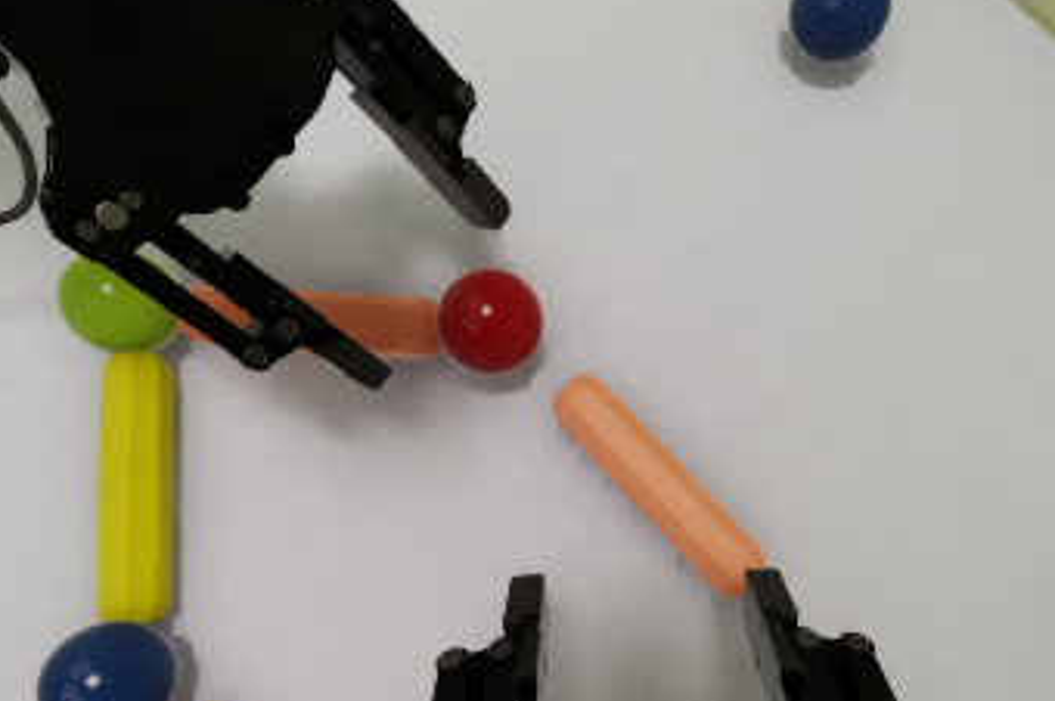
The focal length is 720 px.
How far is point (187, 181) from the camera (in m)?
0.152
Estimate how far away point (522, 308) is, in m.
0.214
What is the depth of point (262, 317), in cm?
17.1
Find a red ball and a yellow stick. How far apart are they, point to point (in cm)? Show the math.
Red ball: pixel (470, 311), depth ~ 21.0 cm
Yellow stick: pixel (144, 426), depth ~ 22.1 cm
Difference across the image ~ 10.7 cm
Depth difference = 22.1 - 21.0 = 1.1 cm
Distance = sqrt(difference across the image**2 + depth difference**2) = sqrt(10.7**2 + 1.1**2) = 10.8 cm
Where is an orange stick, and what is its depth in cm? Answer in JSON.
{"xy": [606, 420], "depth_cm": 22.0}
